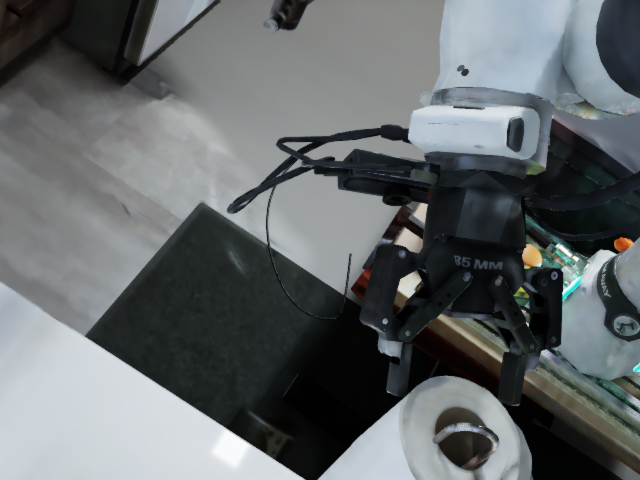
Guess how far the point at (339, 379) is from the lens. Give it in feet.
=> roughly 6.7 ft
Guess how far the point at (53, 95) is from the lens. Give it in feet.
=> roughly 7.3 ft
Guess how far the point at (558, 400) is from the lens. Give it in feet.
=> roughly 4.2 ft
Guess how far the point at (439, 372) is from the lens. Give it in feet.
=> roughly 6.5 ft
